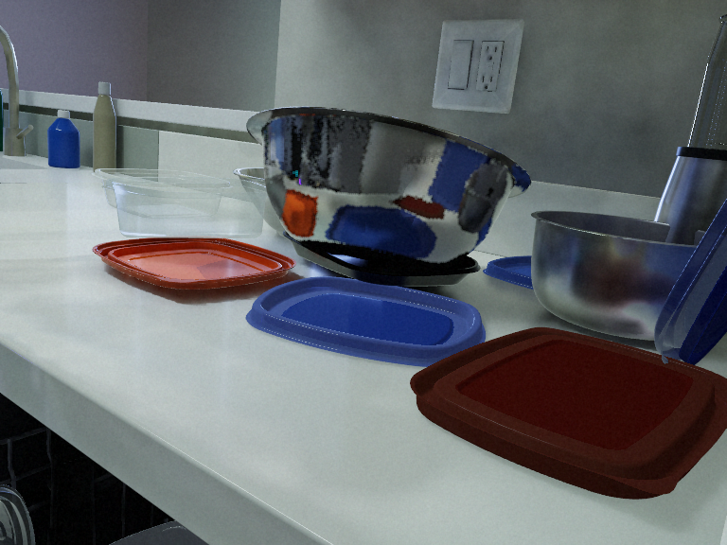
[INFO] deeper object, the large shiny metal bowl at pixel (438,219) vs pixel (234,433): The large shiny metal bowl at pixel (438,219).
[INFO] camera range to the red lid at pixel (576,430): 304 millimeters.
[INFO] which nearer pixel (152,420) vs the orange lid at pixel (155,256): Pixel (152,420).
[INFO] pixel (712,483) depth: 295 millimeters.
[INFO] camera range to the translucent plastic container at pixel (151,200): 568 millimeters.
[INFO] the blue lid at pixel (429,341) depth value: 449 millimeters.
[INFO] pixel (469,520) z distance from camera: 246 millimeters.
